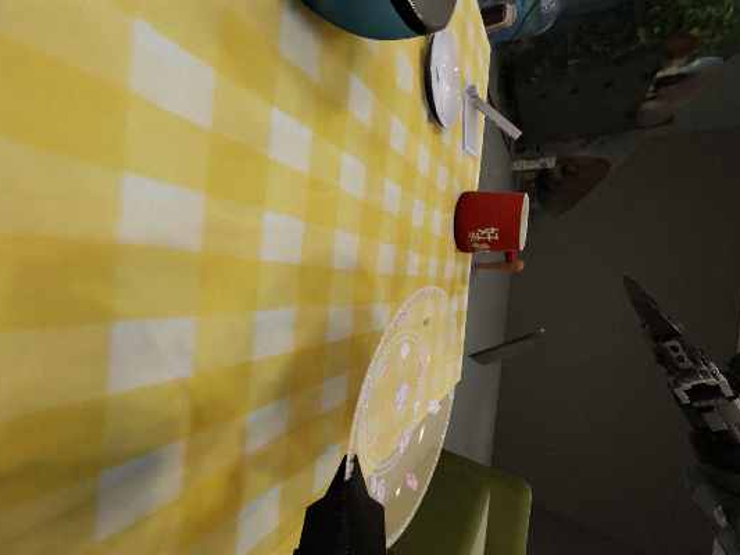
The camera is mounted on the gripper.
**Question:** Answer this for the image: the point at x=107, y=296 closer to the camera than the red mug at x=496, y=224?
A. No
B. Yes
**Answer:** B.

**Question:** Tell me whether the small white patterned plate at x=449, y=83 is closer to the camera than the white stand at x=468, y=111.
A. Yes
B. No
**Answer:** A.

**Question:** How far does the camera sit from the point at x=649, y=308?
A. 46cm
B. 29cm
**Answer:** B.

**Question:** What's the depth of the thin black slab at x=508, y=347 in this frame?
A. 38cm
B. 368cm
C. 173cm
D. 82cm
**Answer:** A.

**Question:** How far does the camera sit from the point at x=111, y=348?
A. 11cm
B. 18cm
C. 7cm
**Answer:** A.

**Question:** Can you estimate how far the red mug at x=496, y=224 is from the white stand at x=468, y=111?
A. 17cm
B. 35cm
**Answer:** A.

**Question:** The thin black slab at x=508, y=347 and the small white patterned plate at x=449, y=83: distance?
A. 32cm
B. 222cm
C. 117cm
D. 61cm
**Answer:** A.

